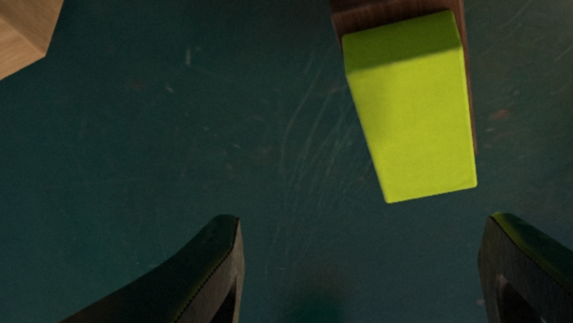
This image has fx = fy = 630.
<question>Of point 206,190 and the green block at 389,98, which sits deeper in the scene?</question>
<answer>point 206,190</answer>
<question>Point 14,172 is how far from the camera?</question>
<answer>27.0 centimetres</answer>
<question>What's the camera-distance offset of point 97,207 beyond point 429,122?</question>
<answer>14.8 centimetres</answer>
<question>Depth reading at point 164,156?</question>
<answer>26.3 centimetres</answer>
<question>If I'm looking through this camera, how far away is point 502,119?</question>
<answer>24.7 centimetres</answer>
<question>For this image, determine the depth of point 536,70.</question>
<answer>22.7 centimetres</answer>
